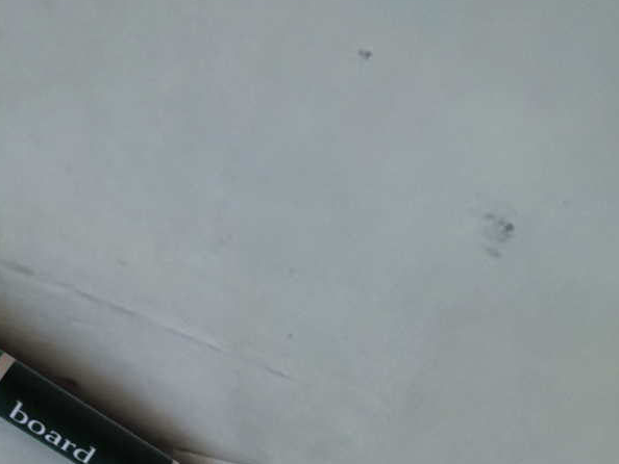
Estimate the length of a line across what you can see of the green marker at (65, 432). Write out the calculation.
Actual size ≈ 1.7 cm
Endpoints: (54, 451), (84, 403)
Size in pixels = sqrt((84 - 54)^2 + (451 - 403)^2) = 57 px
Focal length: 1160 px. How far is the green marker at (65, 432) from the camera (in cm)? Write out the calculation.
Distance from the camera = focal length * actual size / size in pixels = 1160 * 1.7 / 57 = 34.6 cm
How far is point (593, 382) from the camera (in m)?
0.356
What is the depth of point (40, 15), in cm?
31.7
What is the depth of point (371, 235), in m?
0.339
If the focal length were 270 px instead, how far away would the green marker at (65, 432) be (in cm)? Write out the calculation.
Distance from the camera = focal length * actual size / size in pixels = 270 * 1.7 / 57 = 8.1 cm
